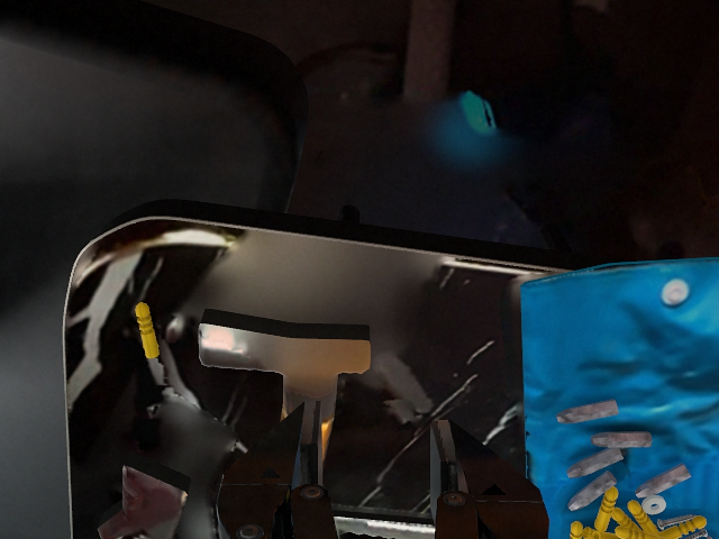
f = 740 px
### For this image, determine the depth of the yellow wall plug seen at <699, 524>.
The image puts the yellow wall plug seen at <699, 524> at a depth of 31.6 cm.

### Quick one: the surface at <713, 418> nearer the lens than the surface at <282, 143>? True or false?
True.

### depth of the surface at <18, 389>
Relative to the camera, the surface at <18, 389> sits at a depth of 68.3 cm.

### Looking from the camera, how much further away is the surface at <138, 85> than the surface at <329, 361>?
The extra depth of the surface at <138, 85> over the surface at <329, 361> is 28.4 cm.

### For this image, determine the depth of the hammer seen at <283, 347>.
The camera depth at the hammer seen at <283, 347> is 26.9 cm.

